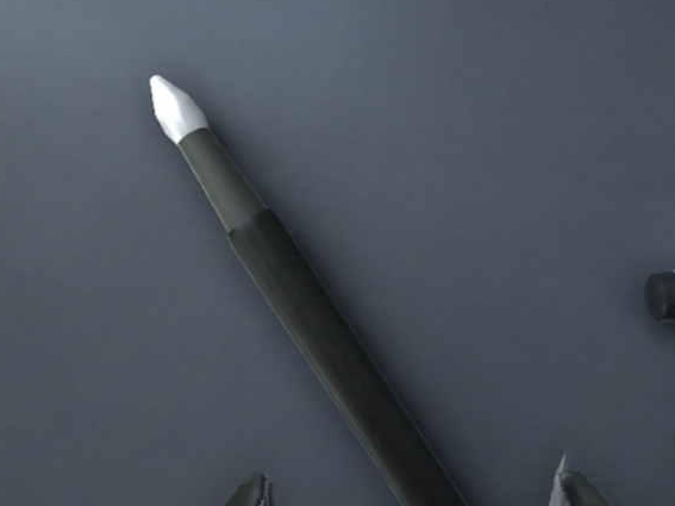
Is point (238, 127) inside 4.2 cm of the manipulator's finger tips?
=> no
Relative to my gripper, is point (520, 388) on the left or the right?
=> Pretty sure it's right.
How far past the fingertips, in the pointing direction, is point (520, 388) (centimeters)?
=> 2.4 cm in the pointing direction.
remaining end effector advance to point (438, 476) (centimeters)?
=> Still 0.8 cm.
